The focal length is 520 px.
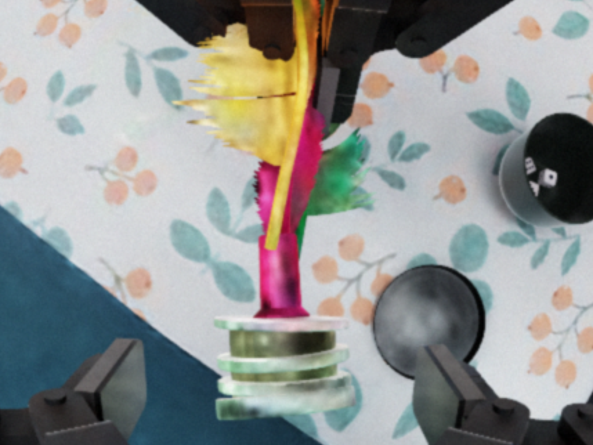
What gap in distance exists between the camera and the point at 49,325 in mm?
365

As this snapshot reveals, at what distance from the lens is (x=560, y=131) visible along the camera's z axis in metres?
0.352

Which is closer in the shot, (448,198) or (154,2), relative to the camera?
(154,2)

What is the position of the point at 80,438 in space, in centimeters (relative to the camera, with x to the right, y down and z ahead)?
(-3.5, 3.6, 7.6)

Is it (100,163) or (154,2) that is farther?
(100,163)

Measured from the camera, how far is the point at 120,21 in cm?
39.0

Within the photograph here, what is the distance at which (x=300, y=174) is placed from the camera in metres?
0.155

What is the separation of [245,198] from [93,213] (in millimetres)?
116

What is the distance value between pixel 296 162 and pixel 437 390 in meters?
0.076

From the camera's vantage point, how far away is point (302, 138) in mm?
155

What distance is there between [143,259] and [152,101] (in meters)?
0.121

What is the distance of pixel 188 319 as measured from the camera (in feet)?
1.208

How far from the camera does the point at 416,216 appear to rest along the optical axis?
1.250 ft

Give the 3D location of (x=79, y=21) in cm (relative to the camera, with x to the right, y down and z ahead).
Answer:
(-18.0, -16.8, 38.9)

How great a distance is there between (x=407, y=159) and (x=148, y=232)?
0.200 m

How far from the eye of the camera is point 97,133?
38.0cm

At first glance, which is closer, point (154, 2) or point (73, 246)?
point (154, 2)
